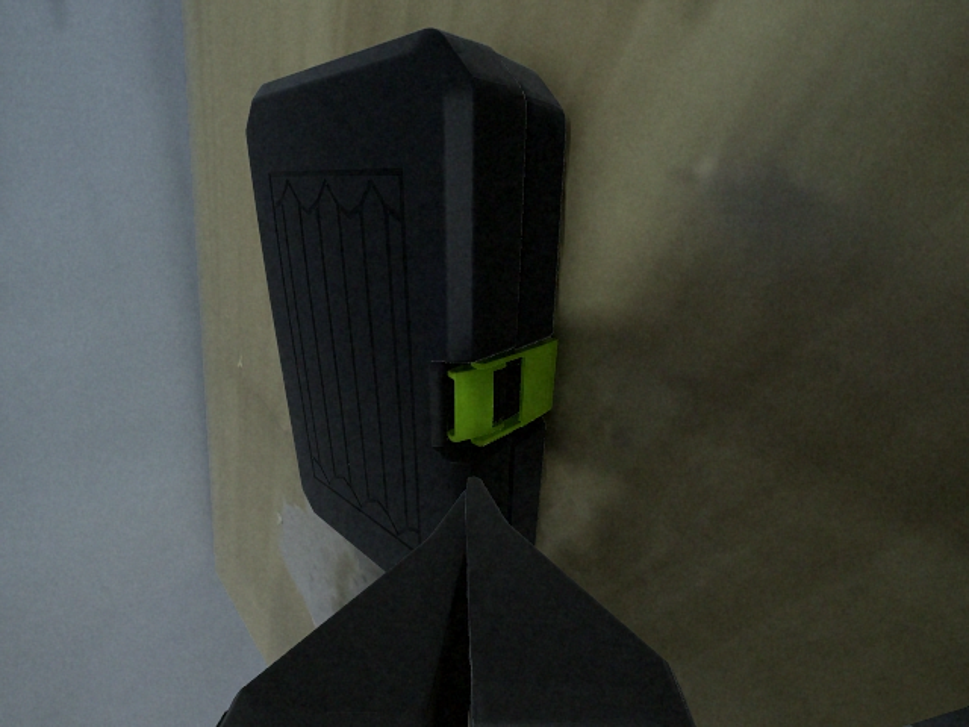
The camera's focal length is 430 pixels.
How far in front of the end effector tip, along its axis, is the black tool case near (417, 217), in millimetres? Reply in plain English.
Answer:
Along the tool axis, the black tool case near (417, 217) sits beyond the tool tip by 57 mm.
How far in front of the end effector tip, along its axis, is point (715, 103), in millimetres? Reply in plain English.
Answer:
Along the tool axis, point (715, 103) sits beyond the tool tip by 62 mm.
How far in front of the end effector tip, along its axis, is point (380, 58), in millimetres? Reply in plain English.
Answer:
Along the tool axis, point (380, 58) sits beyond the tool tip by 70 mm.
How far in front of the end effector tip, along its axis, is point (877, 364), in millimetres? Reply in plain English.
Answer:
Along the tool axis, point (877, 364) sits beyond the tool tip by 25 mm.
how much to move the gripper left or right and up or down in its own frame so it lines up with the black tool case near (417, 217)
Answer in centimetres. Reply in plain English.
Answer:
The in-plane displacement from the gripper axis to the black tool case near (417, 217) amounts to 1.9 cm left and 7.0 cm up.
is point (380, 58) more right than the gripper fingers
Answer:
No
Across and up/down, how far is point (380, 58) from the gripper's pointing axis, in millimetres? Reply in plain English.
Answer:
Aligning the claw with point (380, 58) in the gripper frame takes 30 mm left and 118 mm up.
